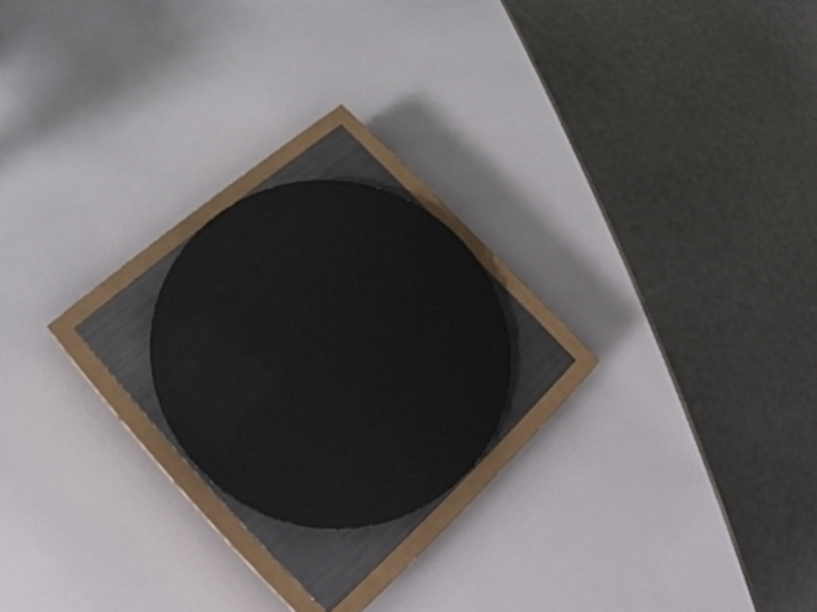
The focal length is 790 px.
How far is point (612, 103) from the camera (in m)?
1.222
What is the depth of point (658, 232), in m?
1.146
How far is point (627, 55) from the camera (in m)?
1.270
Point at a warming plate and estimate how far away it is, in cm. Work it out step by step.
Location: (287, 407)
Endpoints: (184, 218), (465, 506)
Apparent span = sqrt((465 - 184)**2 + (506 - 218)**2) = 402 px
Real span ~ 10.0 cm
Distance from the camera = focal length * real span / apparent span = 790 * 10.0 / 402 = 19.7 cm
